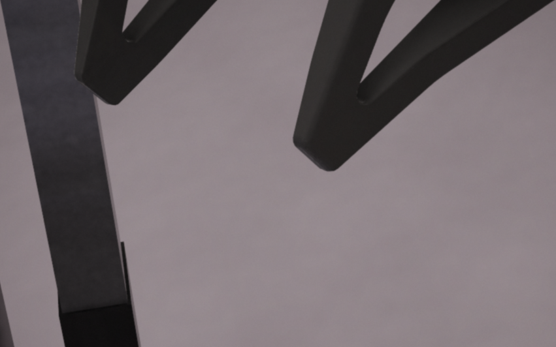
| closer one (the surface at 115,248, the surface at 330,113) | the surface at 330,113 |
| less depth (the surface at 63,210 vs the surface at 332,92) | the surface at 332,92 |
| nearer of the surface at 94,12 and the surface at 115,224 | the surface at 94,12 |
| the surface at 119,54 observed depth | 13.1 inches |
